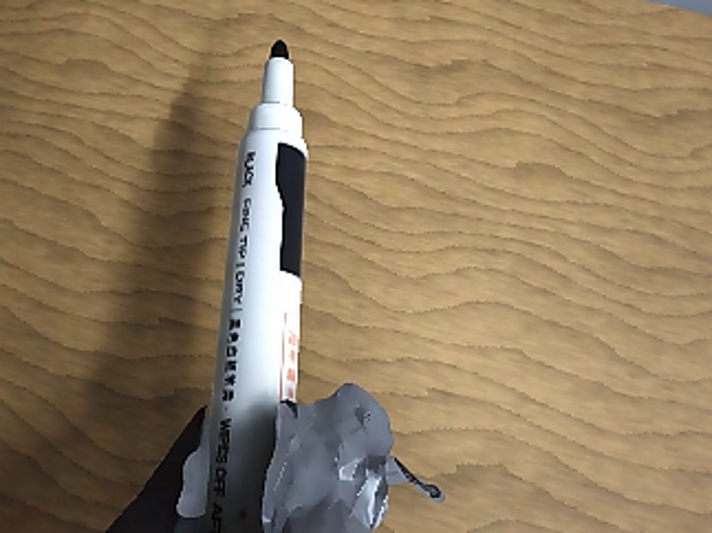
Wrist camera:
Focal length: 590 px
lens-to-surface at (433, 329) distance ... 14.1 centimetres
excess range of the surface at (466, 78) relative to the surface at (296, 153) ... 5.0 centimetres
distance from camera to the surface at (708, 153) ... 16.5 centimetres
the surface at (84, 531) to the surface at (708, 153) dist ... 17.8 centimetres
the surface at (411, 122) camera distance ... 15.9 centimetres
